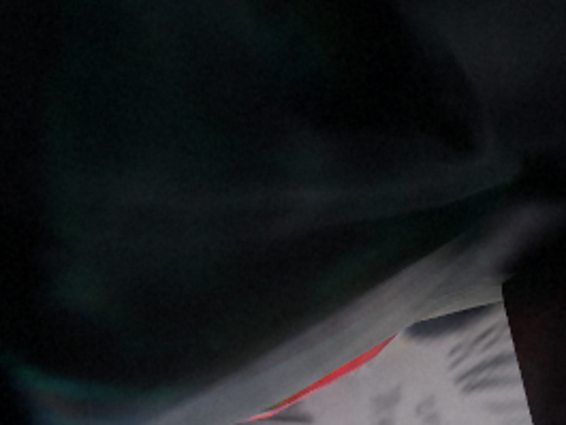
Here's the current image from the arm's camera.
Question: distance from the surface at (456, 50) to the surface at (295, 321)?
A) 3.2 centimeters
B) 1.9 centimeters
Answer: B

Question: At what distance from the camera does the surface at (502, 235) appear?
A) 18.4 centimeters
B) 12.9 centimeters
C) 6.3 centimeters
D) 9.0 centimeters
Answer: D

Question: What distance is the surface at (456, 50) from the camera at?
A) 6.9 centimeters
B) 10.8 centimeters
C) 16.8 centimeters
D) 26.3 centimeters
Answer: A

